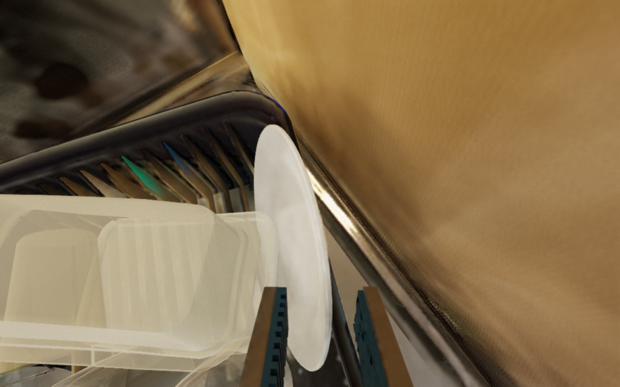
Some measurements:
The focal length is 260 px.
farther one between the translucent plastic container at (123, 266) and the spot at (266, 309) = the translucent plastic container at (123, 266)
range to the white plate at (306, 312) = 6.2 inches
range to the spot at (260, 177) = 8.2 inches
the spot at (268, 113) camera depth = 7.0 inches
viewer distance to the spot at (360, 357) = 3.8 inches
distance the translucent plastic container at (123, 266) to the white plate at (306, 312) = 4.1 inches
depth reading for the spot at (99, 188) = 8.1 inches
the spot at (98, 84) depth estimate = 9.7 inches
